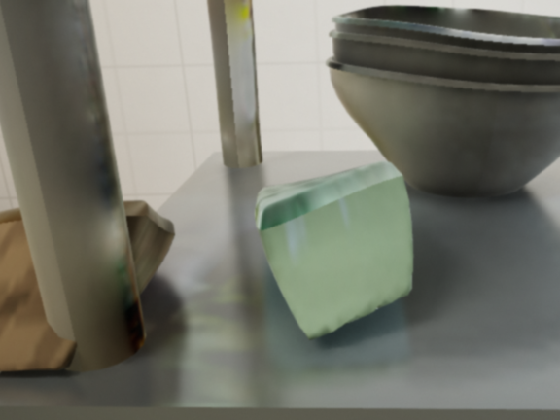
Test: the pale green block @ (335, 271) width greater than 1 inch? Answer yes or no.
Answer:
yes
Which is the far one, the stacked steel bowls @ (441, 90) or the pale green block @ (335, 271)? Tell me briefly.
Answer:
The farther one is the stacked steel bowls.
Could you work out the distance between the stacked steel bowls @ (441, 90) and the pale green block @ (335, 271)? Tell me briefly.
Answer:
It's about 5.0 inches.
